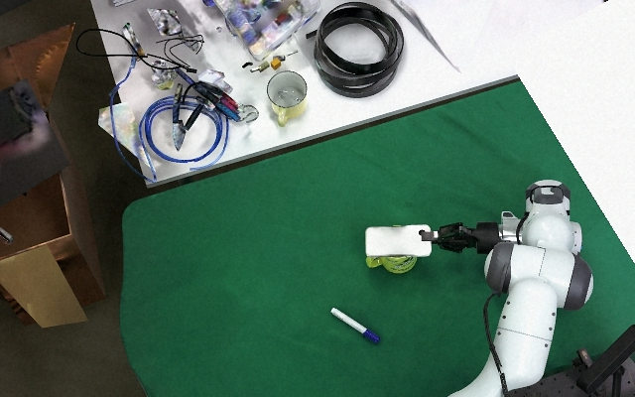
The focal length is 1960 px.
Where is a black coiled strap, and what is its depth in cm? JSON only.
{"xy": [350, 93], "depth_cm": 472.5}
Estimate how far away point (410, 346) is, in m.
4.493
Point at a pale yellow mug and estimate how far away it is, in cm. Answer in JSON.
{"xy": [285, 112], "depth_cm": 466.4}
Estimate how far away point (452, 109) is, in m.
4.692
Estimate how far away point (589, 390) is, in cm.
391.5
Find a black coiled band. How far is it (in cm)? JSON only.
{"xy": [365, 13], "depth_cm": 479.7}
